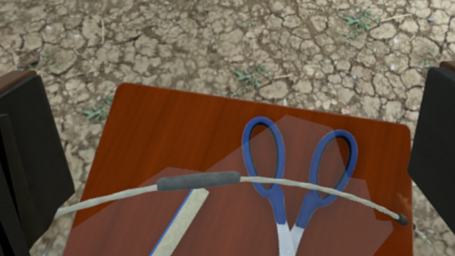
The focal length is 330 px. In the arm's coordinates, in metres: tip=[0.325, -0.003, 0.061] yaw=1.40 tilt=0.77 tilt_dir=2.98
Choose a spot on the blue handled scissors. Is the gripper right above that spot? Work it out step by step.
Blue handled scissors: at (350, 171)
Where the gripper would land: (245, 182)
Gap right in the image ≈ 0.082 m
Gap up in the image ≈ 0.013 m
Image right, in the arm's axes = (cos(yaw), sin(yaw)) = (cos(1.40), sin(1.40)) = (0.170, 0.985)
Image up, in the arm's axes = (-sin(yaw), cos(yaw)) = (-0.985, 0.170)
Move = gap right * image right + gap up * image up = 0.082 * (0.170, 0.985) + 0.013 * (-0.985, 0.170) = (0.001, 0.083) m
New position = tip + move = (0.325, -0.003) + (0.001, 0.083) = (0.326, 0.080) m
Distance to move = sqrt(0.001^2 + 0.083^2) = 0.083 m
Lined up (within 0.02 m)? 0.083 >= 0.02, so no
